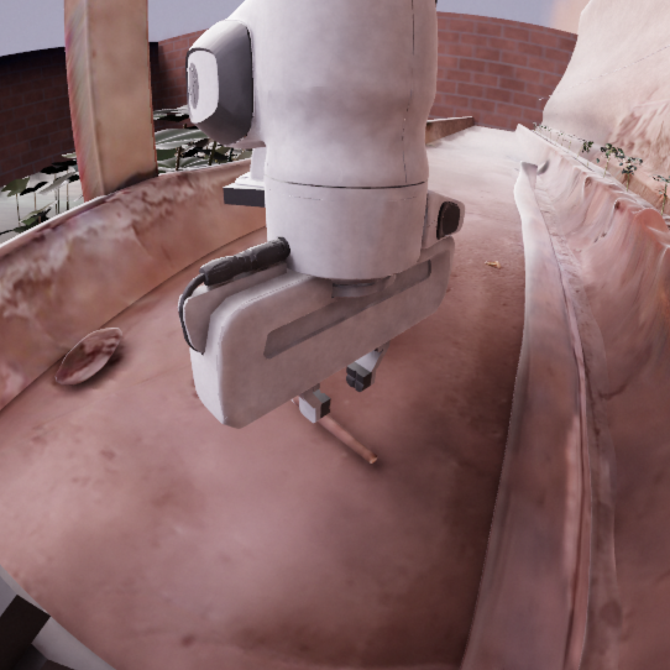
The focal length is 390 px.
If I'm looking through this camera, how far away is the spot at pixel x=297, y=224 (millimetres)? Number only.
=> 179
Along the viewing direction, how far away is the long flat strip near x=527, y=666 (millimetres)? Number only.
=> 143
Estimate depth: the short brown wooden stick near x=343, y=433. (Unit: millimetres) Number only.
=> 304
distance camera the spot at pixel x=569, y=485
(Unit: millimetres) Number only.
=> 249
The spot at pixel x=350, y=359 is it farther from camera than the spot at pixel x=314, y=26? Answer yes or no.
=> yes
Guess how far the spot at pixel x=284, y=296 is from the lens. (Unit: millimetres) Number only.
=> 185
